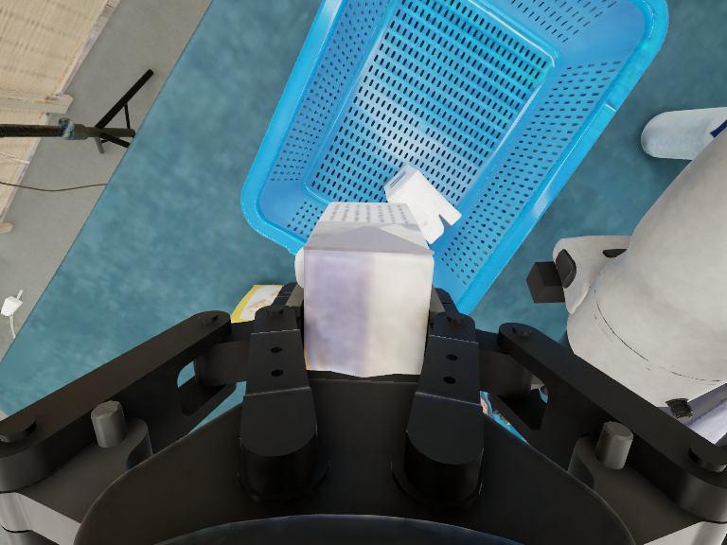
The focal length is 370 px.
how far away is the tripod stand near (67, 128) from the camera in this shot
around 79.5 cm
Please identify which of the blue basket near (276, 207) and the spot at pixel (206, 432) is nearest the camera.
the spot at pixel (206, 432)
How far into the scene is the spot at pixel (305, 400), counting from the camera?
around 6.5 cm
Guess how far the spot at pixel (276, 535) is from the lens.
around 2.6 cm
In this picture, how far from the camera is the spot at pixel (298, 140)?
around 37.9 cm
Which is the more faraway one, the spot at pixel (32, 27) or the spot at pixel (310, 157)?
the spot at pixel (32, 27)
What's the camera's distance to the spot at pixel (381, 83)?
around 41.8 cm
